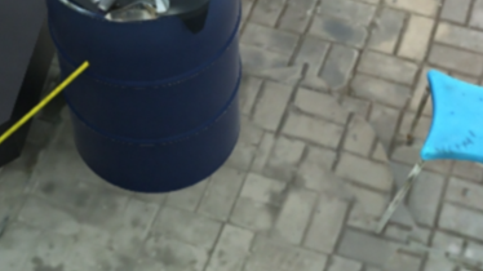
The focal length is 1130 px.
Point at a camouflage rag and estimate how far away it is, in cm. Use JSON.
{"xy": [147, 12], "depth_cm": 288.2}
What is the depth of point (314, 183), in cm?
356.5
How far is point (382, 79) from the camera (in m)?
3.789
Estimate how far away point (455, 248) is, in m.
3.406
